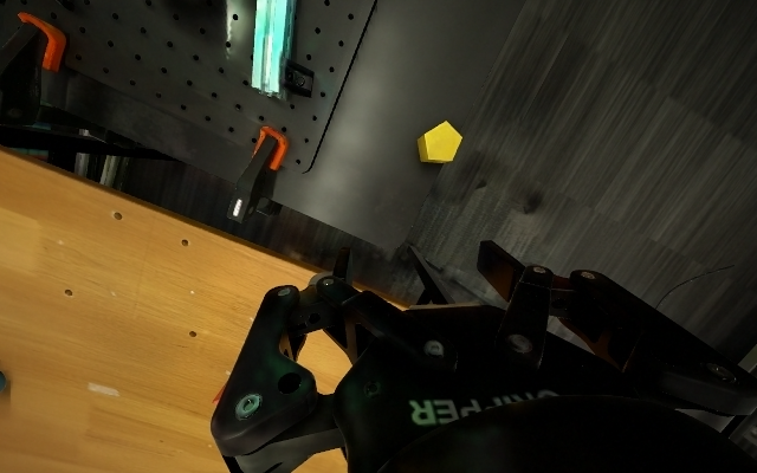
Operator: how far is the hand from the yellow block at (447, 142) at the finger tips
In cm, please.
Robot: About 13.8 centimetres.
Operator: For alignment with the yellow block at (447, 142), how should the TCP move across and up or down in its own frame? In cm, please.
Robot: 5.3 centimetres right; 6.9 centimetres up.
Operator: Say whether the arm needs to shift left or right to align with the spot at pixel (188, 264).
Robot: Left.
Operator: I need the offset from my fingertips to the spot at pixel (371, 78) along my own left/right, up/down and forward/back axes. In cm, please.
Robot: 2.2 centimetres left; 13.4 centimetres up; 15.8 centimetres forward.
